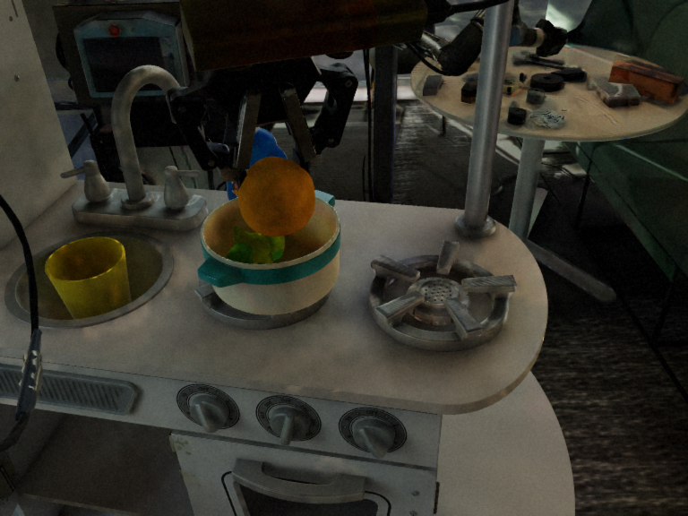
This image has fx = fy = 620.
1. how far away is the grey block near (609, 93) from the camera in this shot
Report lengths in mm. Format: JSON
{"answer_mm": 2118}
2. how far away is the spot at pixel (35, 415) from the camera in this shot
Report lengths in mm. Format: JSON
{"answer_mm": 771}
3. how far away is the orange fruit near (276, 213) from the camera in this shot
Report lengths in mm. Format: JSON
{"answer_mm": 474}
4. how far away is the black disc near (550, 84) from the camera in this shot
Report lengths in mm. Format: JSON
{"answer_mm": 2206}
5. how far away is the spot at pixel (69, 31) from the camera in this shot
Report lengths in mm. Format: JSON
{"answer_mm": 1889}
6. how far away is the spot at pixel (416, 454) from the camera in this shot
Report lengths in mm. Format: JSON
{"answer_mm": 543}
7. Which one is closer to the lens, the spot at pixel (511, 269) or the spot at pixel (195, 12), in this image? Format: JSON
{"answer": "spot at pixel (195, 12)"}
